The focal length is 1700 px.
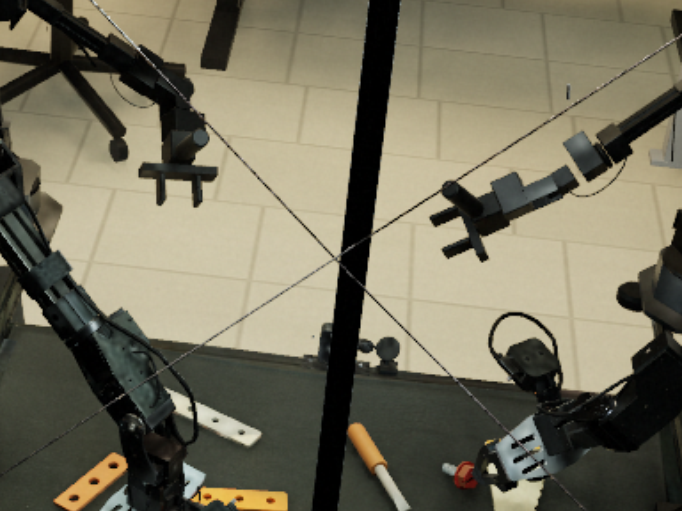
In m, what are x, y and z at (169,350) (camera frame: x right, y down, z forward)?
(-0.216, 0.120, 2.136)

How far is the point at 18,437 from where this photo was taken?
1.966 metres

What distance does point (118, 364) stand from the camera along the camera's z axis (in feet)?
5.324

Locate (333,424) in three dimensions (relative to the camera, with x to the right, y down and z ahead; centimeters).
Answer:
(-0.6, 12.6, 126.3)

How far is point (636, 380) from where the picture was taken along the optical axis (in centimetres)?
170.3

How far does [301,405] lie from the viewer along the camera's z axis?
2.072m

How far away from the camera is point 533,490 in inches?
77.69

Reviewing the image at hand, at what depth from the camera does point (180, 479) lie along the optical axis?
167.1cm

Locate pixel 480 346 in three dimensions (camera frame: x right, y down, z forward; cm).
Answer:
(28.7, 18.9, 353.5)

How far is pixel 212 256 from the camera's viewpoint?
372.0 centimetres

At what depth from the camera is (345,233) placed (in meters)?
1.166

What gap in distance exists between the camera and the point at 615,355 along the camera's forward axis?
140.08 inches
